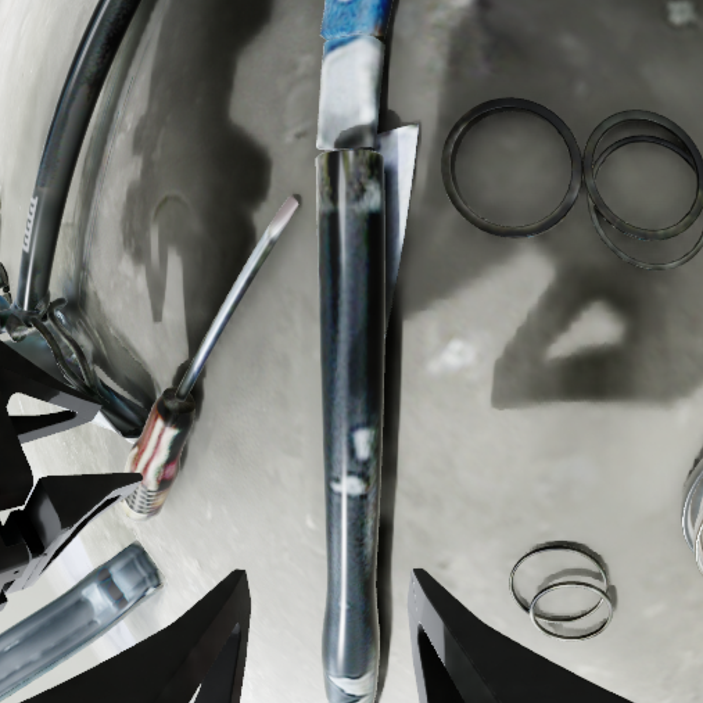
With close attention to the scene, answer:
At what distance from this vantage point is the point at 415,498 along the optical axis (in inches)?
6.04

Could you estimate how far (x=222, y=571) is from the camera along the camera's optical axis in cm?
25.7

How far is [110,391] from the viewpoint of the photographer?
0.843 ft

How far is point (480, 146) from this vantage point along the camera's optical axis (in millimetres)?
113

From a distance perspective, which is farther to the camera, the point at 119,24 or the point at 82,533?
the point at 82,533

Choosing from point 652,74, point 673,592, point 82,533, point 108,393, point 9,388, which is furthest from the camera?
point 82,533

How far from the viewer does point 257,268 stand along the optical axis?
0.166 meters

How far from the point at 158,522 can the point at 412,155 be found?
1.065 feet

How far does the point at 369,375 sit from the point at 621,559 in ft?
0.364

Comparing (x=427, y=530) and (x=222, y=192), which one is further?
(x=222, y=192)

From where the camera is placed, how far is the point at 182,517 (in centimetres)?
27.0

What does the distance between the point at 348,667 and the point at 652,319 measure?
194 mm

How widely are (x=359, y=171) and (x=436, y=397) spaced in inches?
3.06

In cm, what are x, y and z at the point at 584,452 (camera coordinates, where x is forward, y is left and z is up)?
(11.4, -7.4, -3.1)

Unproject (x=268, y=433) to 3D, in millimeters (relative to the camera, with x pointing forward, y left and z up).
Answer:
(192, 40, -39)

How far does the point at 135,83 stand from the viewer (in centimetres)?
20.1

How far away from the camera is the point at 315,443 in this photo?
0.579 ft
